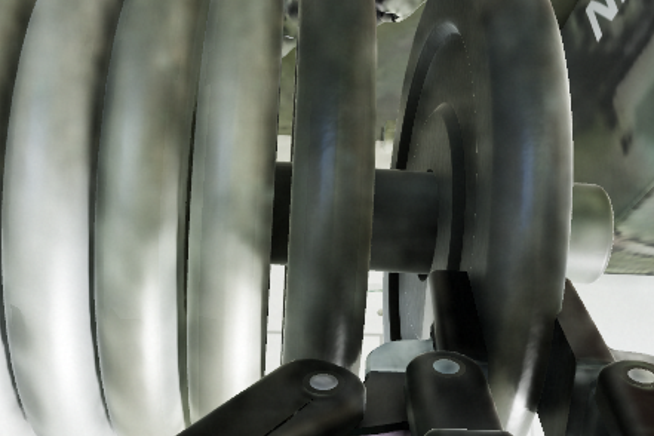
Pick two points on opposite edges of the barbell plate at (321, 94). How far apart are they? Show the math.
Physical size ≈ 1.4 cm
Edge pixels: (292, 172), (374, 176)
Size in the image = sqrt((374 - 292)^2 + (176 - 172)^2) = 82 px
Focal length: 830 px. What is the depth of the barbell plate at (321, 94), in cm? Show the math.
Depth = focal length * physical size / size in the image = 830 * 1.4 / 82 = 14.2 cm
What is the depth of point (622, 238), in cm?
150.6
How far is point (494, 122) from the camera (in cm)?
14.9
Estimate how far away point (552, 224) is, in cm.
14.2
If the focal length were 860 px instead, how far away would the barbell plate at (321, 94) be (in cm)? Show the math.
Depth = focal length * physical size / size in the image = 860 * 1.4 / 82 = 14.7 cm
